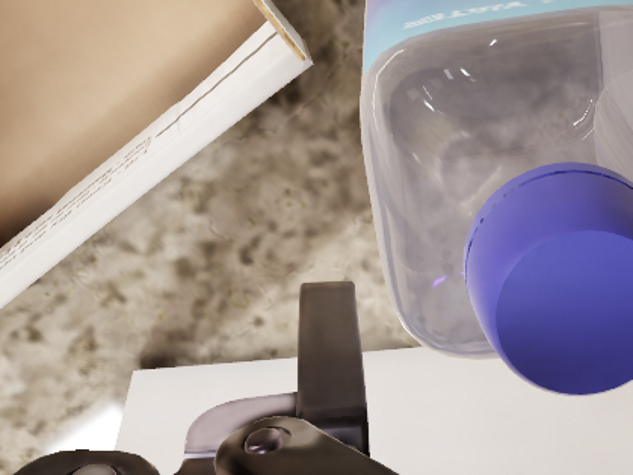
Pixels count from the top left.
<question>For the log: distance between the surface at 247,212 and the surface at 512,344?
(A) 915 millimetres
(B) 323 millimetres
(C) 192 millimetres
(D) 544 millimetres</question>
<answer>(C)</answer>
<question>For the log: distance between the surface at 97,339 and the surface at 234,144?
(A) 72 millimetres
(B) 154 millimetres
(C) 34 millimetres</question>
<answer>(A)</answer>
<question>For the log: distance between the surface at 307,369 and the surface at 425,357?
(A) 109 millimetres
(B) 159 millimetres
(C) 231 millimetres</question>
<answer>(C)</answer>
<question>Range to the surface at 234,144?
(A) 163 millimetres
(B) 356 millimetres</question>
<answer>(B)</answer>
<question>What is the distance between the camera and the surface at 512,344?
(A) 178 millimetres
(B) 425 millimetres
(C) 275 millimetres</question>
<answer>(A)</answer>
